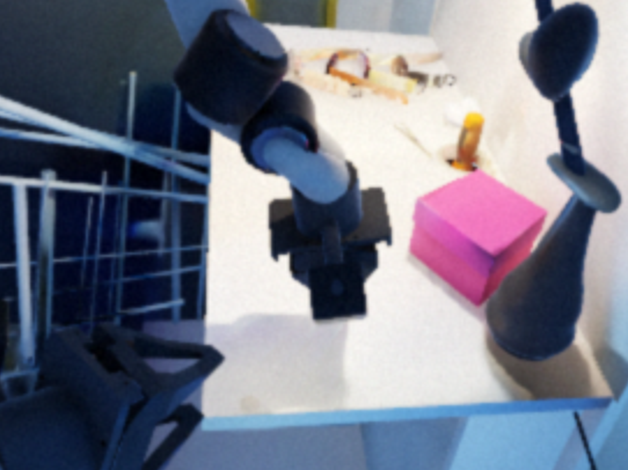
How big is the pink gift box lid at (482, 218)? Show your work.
True span ≈ 10.8 cm
Edge pixels: (440, 185), (521, 248)
Span in the image = √((521 - 440)² + (248 - 185)²) = 103 px
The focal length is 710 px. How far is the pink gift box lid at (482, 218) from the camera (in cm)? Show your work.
Depth = focal length · true span / span in the image = 710 · 10.8 / 103 = 74.4 cm
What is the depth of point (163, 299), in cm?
198.9
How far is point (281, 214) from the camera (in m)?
0.611
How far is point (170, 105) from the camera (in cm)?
162.4
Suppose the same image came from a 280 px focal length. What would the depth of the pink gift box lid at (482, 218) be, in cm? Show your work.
Depth = focal length · true span / span in the image = 280 · 10.8 / 103 = 29.4 cm
